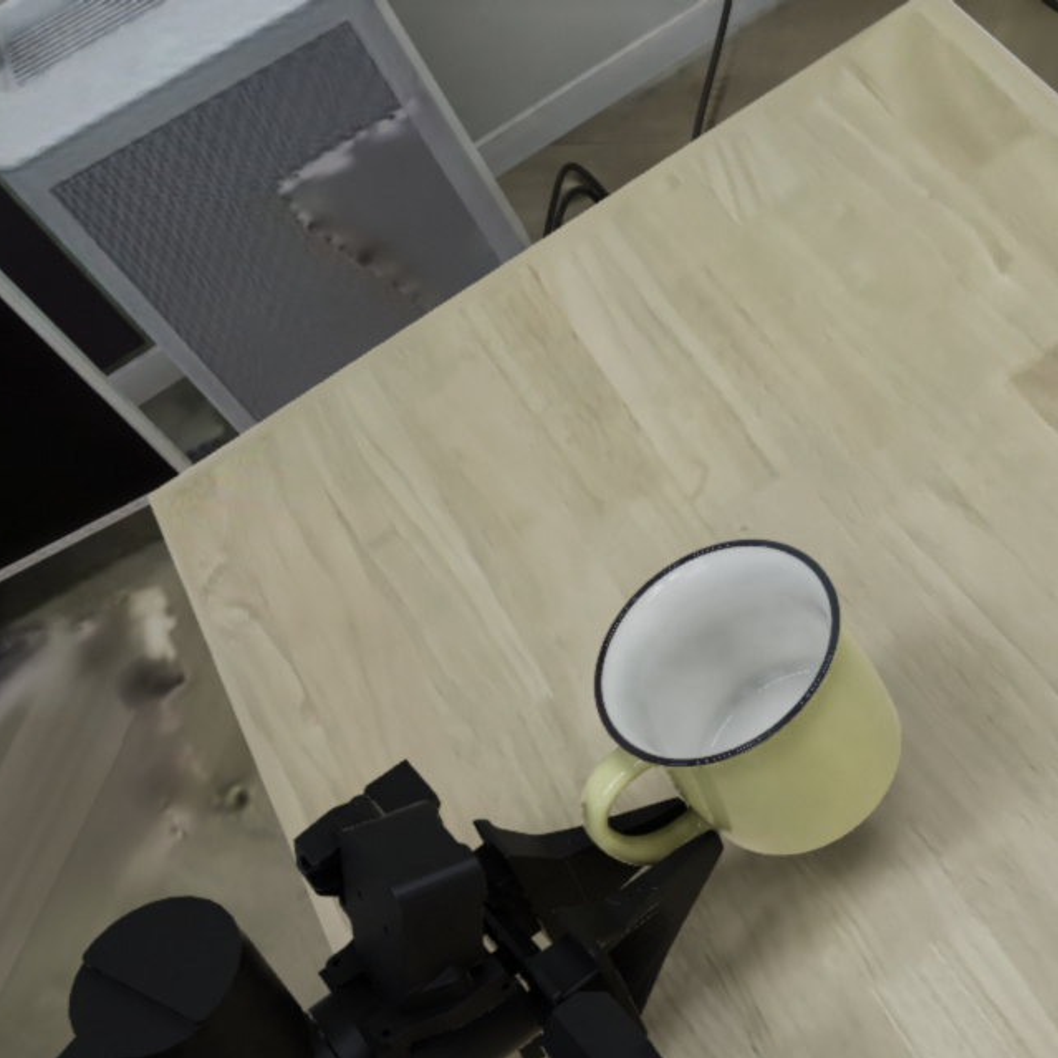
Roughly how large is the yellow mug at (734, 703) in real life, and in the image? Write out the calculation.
Actual size ≈ 11.5 cm
Opposite edges: (721, 543), (746, 848)
Apparent size = √((746 − 721)² + (848 − 543)²) = 306 px
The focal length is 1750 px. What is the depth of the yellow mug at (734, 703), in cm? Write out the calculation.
Distance from the camera = focal length × actual size / apparent size = 1750 × 11.5 / 306 = 65.8 cm
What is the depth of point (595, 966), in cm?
60.9
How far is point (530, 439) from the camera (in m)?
0.880
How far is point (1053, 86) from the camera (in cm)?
187.2
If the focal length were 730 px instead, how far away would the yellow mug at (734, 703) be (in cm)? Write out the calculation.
Distance from the camera = focal length × actual size / apparent size = 730 × 11.5 / 306 = 27.4 cm
